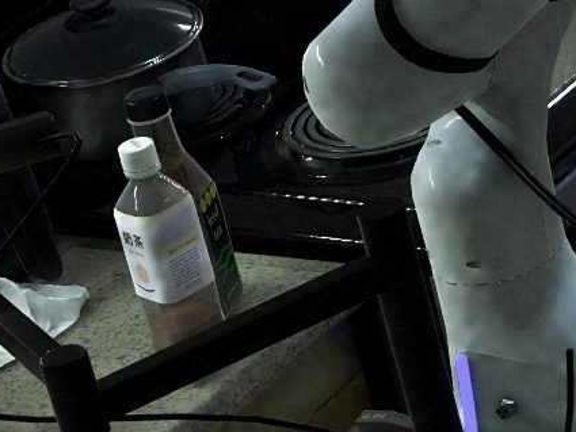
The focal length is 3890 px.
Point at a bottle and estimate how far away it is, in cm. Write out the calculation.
Pixel: (144, 218)
Edges: (129, 266), (205, 244)
Apparent span = √((205 - 129)² + (266 - 244)²) = 79 px
Actual span ≈ 6.8 cm
Depth = focal length × actual span / apparent span = 3890 × 6.8 / 79 = 334.8 cm
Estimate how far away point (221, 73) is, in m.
3.53
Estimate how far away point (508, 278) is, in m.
3.06
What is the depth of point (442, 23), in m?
2.91
